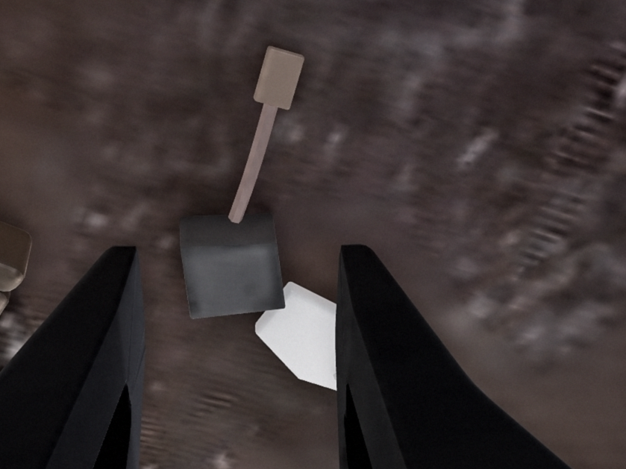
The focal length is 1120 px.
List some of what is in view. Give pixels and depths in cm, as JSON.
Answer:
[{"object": "dark grey square block", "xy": [235, 253], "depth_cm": 12.8}]

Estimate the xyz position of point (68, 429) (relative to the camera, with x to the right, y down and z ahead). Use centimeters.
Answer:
(-1.8, 1.4, 8.2)

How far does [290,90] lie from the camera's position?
0.12 meters

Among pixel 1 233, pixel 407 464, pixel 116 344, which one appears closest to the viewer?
pixel 407 464

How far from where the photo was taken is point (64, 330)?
9.6 centimetres

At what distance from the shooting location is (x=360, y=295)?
104mm

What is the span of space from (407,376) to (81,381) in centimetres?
2.5

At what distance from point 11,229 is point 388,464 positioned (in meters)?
0.06

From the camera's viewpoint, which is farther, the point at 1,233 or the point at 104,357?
the point at 1,233

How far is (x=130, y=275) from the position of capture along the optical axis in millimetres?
111

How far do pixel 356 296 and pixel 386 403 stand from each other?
20 millimetres

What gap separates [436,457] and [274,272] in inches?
2.18

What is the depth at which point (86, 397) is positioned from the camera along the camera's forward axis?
0.09 m

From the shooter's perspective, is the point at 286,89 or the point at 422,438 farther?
the point at 286,89

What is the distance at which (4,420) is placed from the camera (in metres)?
0.08

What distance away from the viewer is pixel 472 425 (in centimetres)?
8.2

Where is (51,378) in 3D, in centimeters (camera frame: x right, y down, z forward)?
(-2.0, 1.1, 8.7)

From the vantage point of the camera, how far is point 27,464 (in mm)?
75
